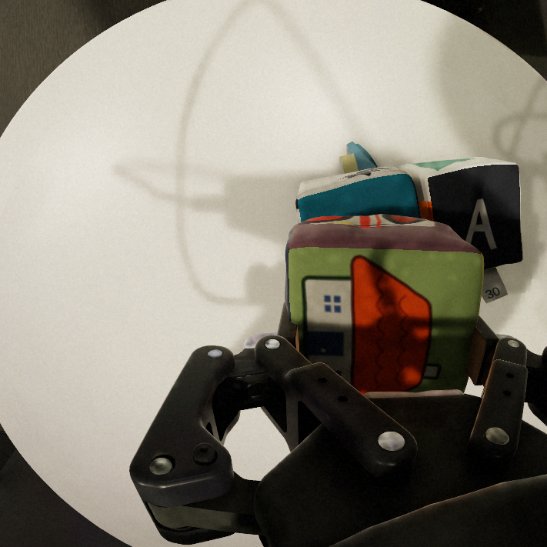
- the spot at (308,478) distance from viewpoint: 7 centimeters
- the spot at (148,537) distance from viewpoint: 54 centimeters
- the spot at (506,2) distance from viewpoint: 74 centimeters
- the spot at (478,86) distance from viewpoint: 25 centimeters
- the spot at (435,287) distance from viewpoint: 12 centimeters
